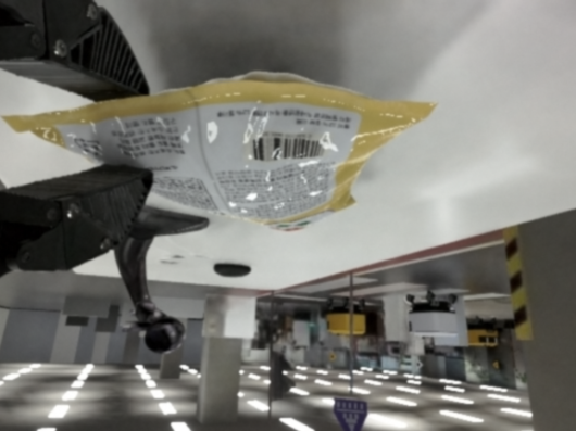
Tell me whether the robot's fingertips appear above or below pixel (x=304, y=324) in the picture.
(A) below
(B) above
B
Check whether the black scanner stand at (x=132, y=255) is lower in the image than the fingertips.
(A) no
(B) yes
B
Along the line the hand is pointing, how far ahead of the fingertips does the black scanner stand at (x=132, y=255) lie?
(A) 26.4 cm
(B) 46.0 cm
A
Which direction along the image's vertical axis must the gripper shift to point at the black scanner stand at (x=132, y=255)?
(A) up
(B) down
B
